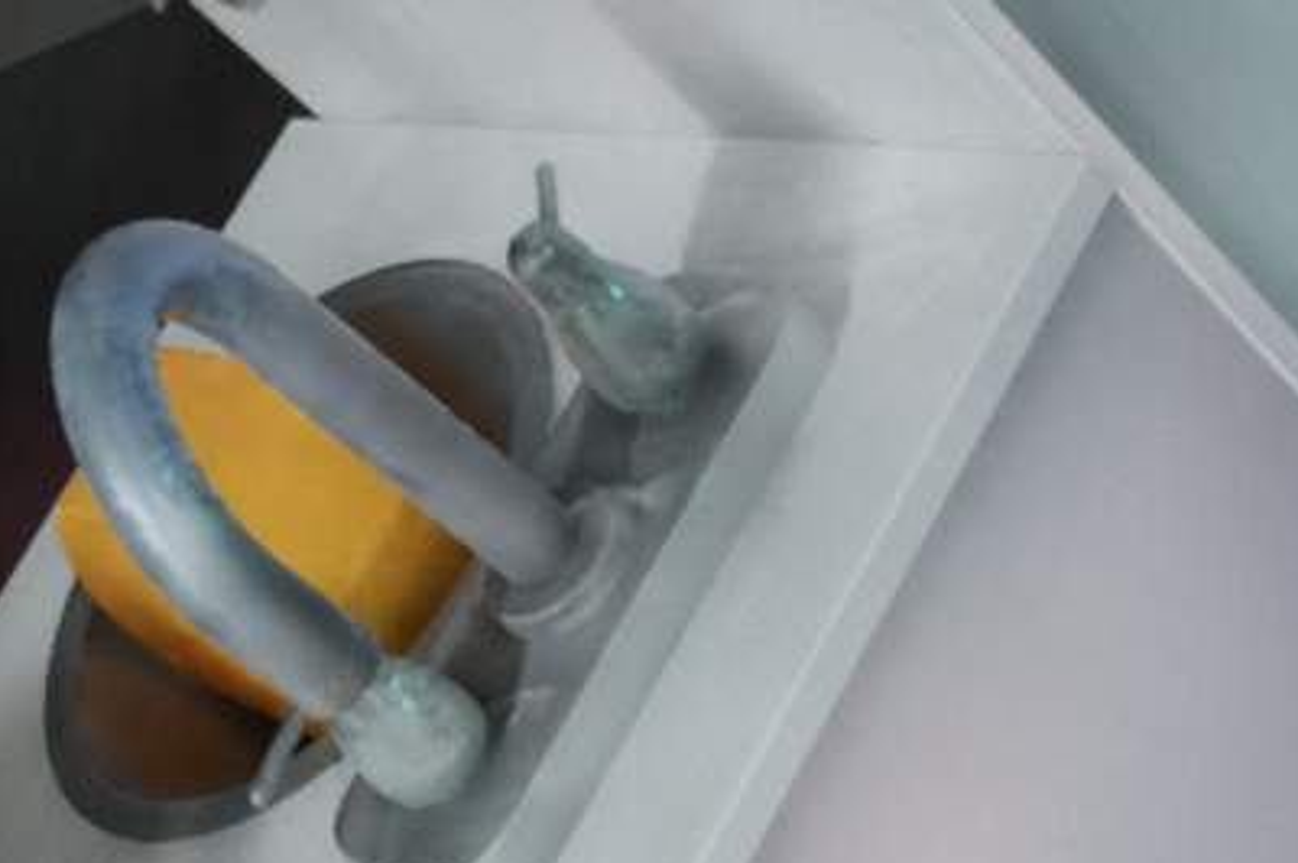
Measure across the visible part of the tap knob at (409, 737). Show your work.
Physical size ≈ 2.7 cm
Edges: (370, 781), (457, 685)
Size in pixels = √((457 − 370)² + (781 − 685)²) = 130 px
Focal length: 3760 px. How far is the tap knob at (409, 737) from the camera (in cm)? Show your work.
Depth = focal length × physical size / size in pixels = 3760 × 2.7 / 130 = 78.1 cm
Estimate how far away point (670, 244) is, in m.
0.873
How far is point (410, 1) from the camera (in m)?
0.907
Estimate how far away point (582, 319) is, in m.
0.794
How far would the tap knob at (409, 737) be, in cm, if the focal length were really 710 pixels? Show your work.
Depth = focal length × physical size / size in pixels = 710 × 2.7 / 130 = 14.7 cm
